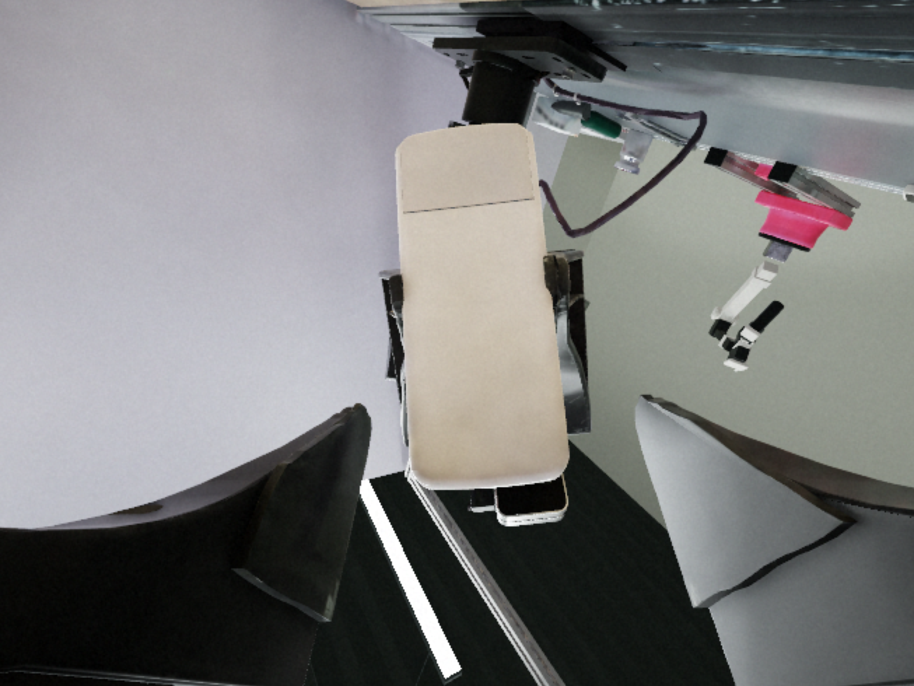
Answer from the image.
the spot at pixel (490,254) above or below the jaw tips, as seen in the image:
above
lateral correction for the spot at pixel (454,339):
left
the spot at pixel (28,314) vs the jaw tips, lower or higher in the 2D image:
higher
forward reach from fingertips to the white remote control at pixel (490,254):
4 cm
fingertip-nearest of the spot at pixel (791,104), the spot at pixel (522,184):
the spot at pixel (522,184)
